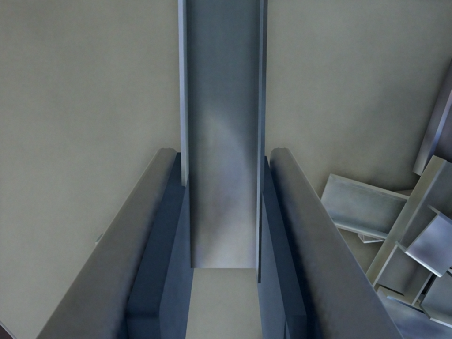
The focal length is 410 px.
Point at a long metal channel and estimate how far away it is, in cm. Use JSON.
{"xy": [208, 133], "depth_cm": 6.6}
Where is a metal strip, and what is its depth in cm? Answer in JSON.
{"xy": [436, 245], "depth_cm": 9.6}
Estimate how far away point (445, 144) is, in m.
0.109
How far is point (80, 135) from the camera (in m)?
0.117
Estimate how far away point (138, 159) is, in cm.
11.8
